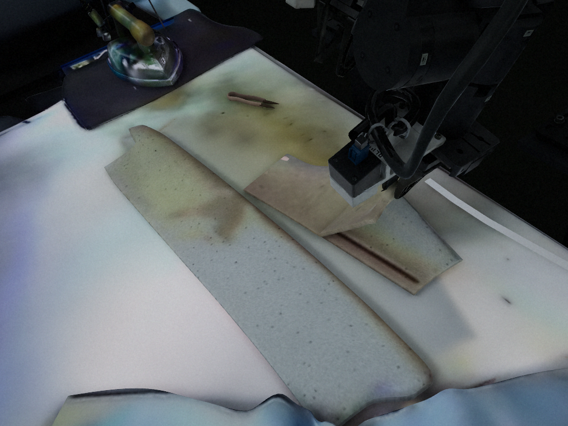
Operator: For the white strip near (466, 207) and the surface at (282, 347), whose distance to the camera is larger? Return JSON.
Robot: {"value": "white strip near (466, 207)"}
Operator: Which of the two, the dark grey iron rest mat near (201, 33) or the small brown thread snips near (239, 95), is further from the camera? Return JSON.
Robot: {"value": "dark grey iron rest mat"}
Operator: Compute the depth of the surface at (357, 223) in camera coordinates. In metres, please. No need to be exact. Return JSON.
Robot: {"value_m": 0.51}
Operator: What depth would a depth sensor at the camera report for the surface at (213, 211) in metres? No need to be exact. Return JSON.
Robot: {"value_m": 0.67}
